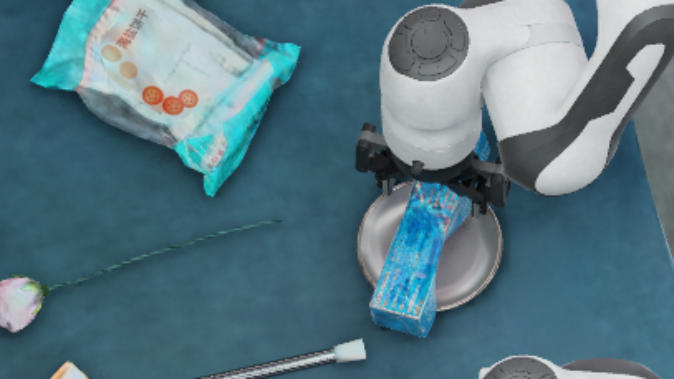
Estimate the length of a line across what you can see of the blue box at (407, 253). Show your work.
Physical size ≈ 5.0 cm
Edges: (389, 247), (438, 264)
Size in the image = √((438 - 389)² + (264 - 247)²) = 52 px
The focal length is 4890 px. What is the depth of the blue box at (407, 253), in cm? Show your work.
Depth = focal length · physical size / size in the image = 4890 · 5.0 / 52 = 470.2 cm
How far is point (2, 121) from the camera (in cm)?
463.0
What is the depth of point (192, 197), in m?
4.603
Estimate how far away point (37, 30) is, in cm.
466.5
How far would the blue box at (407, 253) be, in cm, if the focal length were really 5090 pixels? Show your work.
Depth = focal length · physical size / size in the image = 5090 · 5.0 / 52 = 489.4 cm
